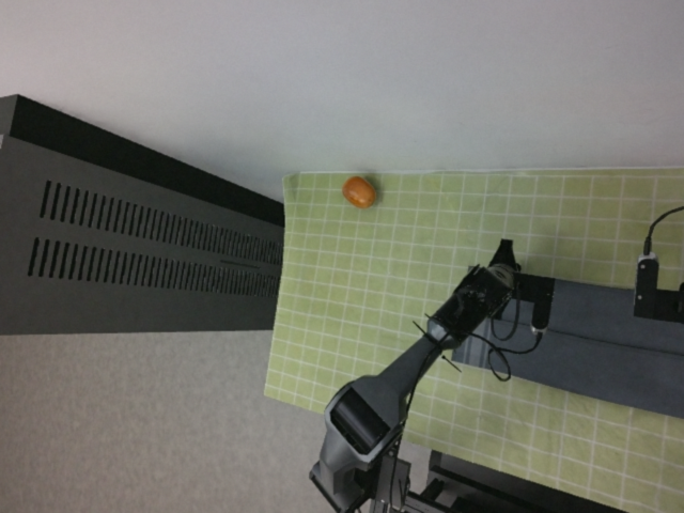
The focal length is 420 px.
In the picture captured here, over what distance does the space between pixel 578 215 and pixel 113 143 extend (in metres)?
1.039

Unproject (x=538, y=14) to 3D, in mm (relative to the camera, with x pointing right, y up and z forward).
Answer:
(193, 238, 417)

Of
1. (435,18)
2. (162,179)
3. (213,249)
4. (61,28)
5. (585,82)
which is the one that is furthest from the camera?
(213,249)

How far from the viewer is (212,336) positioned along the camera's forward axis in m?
2.197

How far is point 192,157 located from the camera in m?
1.143

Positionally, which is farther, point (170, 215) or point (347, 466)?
point (170, 215)

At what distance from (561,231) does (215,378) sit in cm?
183.4

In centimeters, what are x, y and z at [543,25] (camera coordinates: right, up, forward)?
(20.5, 23.5, 43.1)

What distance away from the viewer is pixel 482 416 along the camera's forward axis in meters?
0.824

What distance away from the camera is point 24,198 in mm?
870

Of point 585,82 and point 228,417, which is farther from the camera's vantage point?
point 228,417

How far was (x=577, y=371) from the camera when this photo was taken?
749 mm

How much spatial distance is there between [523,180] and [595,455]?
515 mm

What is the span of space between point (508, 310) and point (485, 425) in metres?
0.227

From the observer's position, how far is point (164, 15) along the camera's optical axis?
0.510m

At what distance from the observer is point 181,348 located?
7.518 ft

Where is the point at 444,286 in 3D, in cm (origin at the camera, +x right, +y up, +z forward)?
(21.6, -6.4, 89.5)

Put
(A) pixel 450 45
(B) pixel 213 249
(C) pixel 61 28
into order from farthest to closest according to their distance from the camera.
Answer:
(B) pixel 213 249 → (C) pixel 61 28 → (A) pixel 450 45

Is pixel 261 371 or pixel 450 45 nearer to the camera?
pixel 450 45

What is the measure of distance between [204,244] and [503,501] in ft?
3.822

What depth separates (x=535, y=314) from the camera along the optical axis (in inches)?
27.14

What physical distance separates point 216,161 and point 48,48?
0.526 meters

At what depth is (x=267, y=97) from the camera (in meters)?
0.699
